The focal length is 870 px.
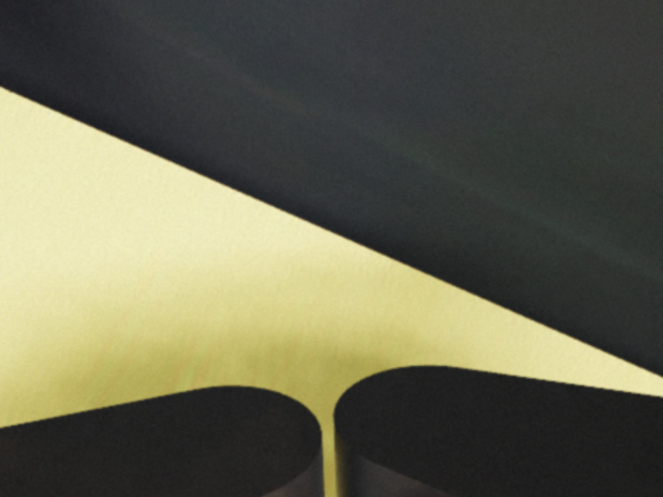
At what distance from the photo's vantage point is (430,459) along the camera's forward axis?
0.325 ft

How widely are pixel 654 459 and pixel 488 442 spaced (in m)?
0.02

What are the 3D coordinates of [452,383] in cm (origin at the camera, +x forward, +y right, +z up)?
(11.5, 1.6, -1.8)

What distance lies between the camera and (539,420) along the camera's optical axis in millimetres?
106

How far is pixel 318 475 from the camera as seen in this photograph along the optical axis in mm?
101

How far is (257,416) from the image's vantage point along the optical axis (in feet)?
0.35

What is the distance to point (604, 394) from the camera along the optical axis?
4.38 inches

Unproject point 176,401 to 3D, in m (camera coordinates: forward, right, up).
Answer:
(0.112, -0.020, -0.020)

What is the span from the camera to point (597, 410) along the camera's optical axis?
0.353 ft

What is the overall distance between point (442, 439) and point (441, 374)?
15 mm

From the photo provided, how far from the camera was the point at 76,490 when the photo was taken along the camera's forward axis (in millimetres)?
95

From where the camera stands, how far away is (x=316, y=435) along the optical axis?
104mm

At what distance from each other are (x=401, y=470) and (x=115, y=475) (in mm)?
33

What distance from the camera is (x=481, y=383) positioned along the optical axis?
4.51 inches

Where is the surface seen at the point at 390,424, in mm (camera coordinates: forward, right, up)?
(106, 7, -22)
